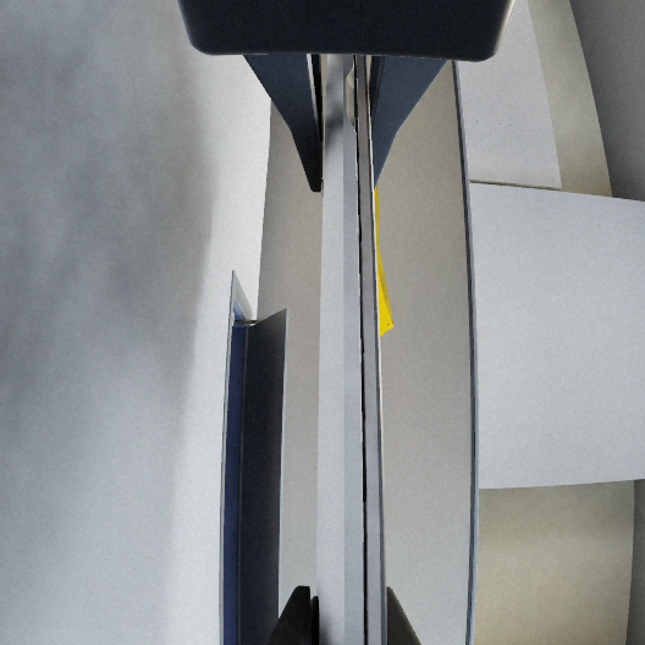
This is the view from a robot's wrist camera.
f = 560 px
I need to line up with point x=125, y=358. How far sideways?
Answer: left: 8.6 centimeters
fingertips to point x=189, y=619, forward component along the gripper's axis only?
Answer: 11.8 centimeters
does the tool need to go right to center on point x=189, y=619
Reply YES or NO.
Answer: NO
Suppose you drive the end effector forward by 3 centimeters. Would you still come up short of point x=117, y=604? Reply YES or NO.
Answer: YES
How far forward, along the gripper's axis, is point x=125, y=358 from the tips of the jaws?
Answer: 10.0 centimeters
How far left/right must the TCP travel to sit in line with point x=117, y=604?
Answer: left: 8.7 centimeters
